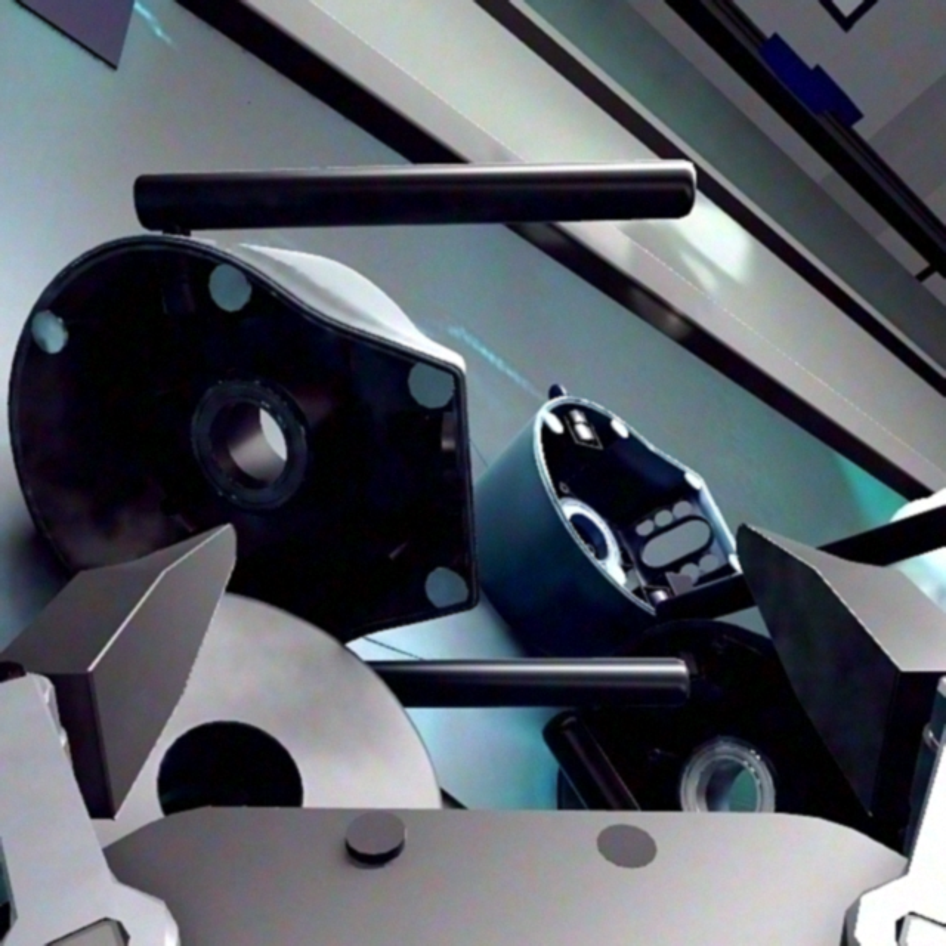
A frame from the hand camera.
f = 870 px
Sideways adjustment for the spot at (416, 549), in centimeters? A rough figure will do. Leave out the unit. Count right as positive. -2
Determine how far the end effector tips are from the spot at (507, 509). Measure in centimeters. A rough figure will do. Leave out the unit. 22
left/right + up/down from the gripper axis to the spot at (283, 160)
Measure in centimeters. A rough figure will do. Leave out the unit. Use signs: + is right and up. [-11, +7]
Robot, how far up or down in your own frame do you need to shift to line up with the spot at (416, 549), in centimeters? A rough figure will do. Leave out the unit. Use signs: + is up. -5
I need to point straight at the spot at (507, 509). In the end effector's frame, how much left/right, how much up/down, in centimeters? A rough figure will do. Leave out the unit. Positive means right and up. [+1, -8]
